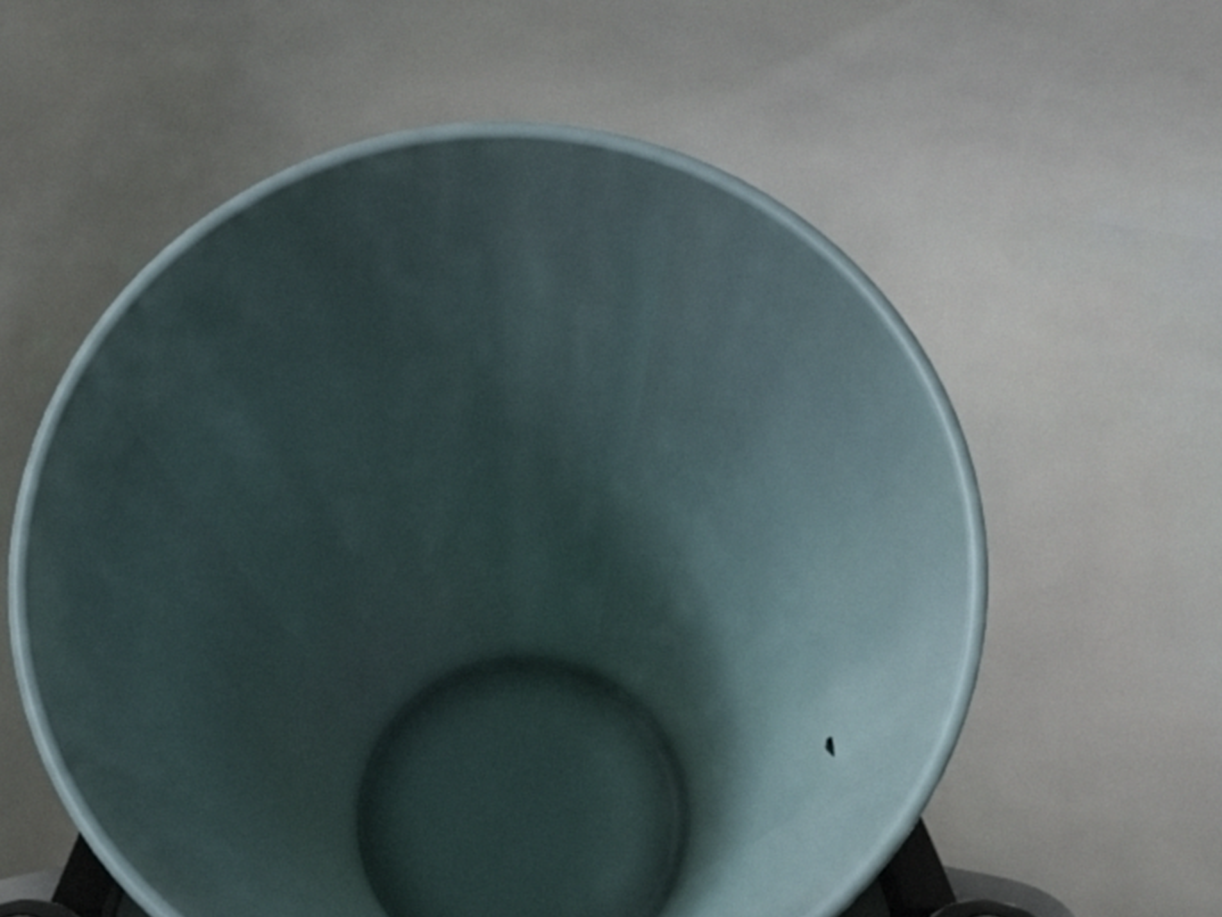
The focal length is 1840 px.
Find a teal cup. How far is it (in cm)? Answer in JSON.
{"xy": [491, 732], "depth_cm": 29.1}
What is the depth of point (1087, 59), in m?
0.317
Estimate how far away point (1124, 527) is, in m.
0.330
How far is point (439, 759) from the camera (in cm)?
29.0
